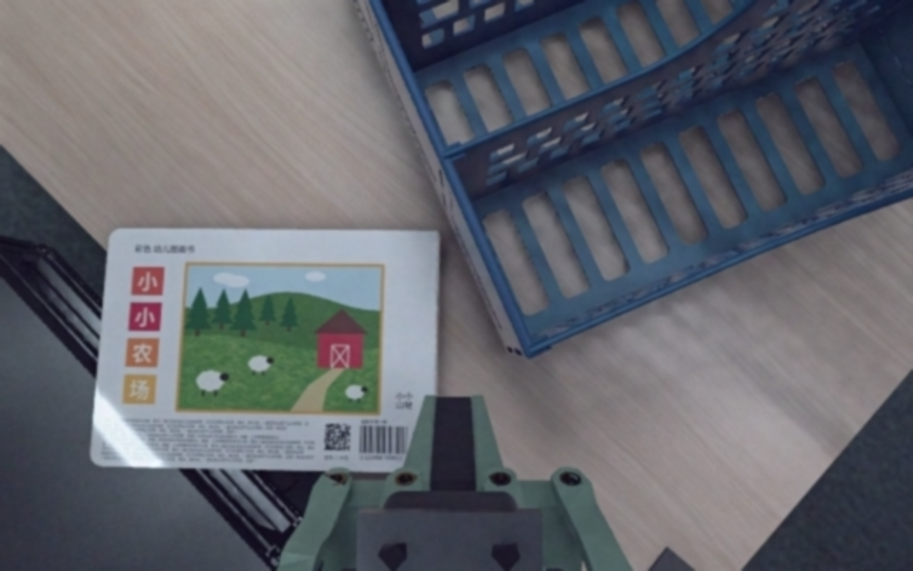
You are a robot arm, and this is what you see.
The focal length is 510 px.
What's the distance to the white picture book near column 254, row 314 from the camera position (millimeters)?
267 millimeters
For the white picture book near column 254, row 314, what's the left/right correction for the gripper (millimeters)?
left by 106 millimeters
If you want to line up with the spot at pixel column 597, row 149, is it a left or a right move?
right
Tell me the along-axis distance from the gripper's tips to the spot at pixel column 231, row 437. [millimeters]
54 millimeters
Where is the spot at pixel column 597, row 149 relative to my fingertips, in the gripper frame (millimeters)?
right by 80 millimeters; up by 100 millimeters; forward by 119 millimeters
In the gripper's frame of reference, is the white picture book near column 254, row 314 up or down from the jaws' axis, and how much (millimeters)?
up by 17 millimeters
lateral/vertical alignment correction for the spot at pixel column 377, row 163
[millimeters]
left by 44 millimeters; up by 92 millimeters
